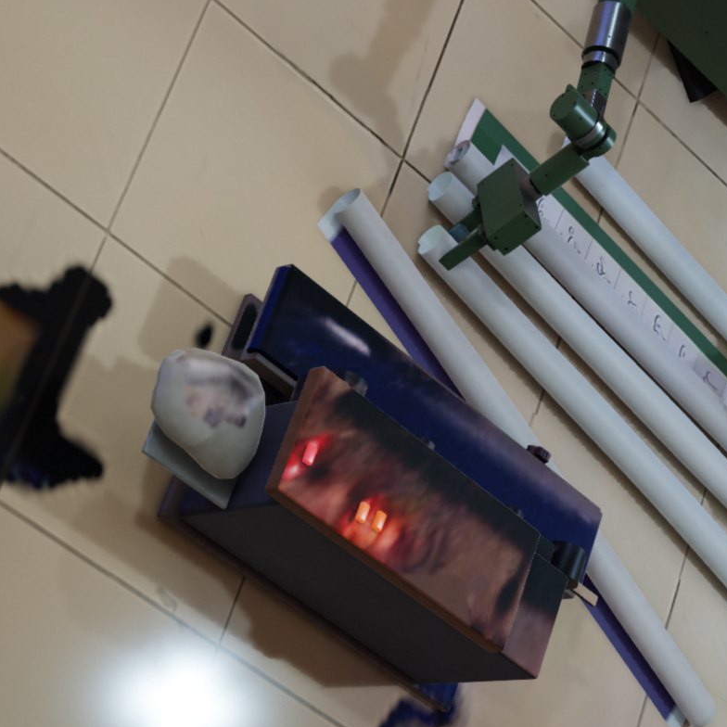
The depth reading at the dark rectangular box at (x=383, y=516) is 3.1 m.
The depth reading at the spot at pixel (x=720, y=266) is 4.1 m.
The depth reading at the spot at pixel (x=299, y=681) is 3.3 m.
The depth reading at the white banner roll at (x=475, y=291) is 3.6 m.
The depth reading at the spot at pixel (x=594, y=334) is 3.8 m.
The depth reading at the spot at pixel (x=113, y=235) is 3.2 m.
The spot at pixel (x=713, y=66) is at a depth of 4.0 m.
